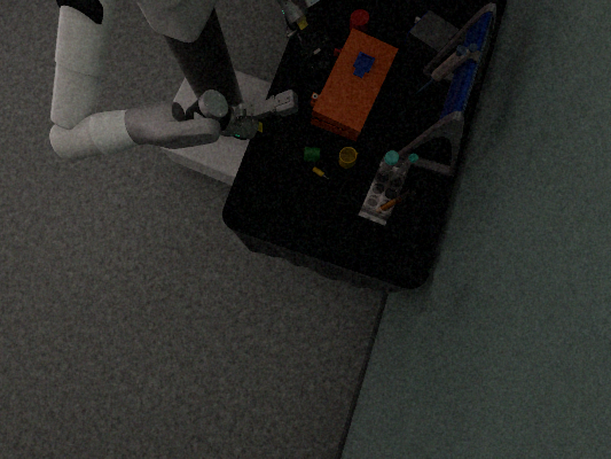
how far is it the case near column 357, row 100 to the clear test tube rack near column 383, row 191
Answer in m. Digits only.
0.27

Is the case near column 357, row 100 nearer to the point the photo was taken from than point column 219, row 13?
Yes.

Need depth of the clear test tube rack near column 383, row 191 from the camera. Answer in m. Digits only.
0.98

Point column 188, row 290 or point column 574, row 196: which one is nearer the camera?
point column 574, row 196

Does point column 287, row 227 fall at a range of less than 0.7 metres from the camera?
No.

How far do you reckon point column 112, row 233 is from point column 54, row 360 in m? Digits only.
0.66

